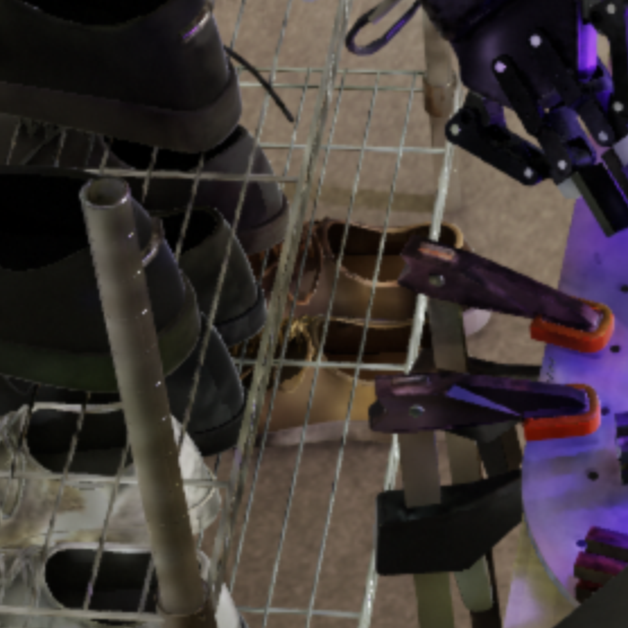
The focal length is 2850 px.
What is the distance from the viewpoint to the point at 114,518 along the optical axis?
205.6cm

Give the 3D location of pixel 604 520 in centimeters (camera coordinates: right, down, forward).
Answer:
(13.4, 9.6, 131.5)

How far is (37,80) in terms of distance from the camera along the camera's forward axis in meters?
1.737

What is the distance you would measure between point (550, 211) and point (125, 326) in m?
1.206

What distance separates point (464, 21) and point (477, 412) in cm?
19.7

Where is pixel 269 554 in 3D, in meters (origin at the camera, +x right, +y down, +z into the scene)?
(-0.035, 0.191, 2.261)

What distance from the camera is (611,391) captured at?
1.368m

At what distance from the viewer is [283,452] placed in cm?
233.2

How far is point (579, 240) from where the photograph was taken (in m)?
1.439

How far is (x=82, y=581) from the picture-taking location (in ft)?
6.620

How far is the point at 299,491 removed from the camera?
2303mm

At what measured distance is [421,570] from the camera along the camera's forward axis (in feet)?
4.655
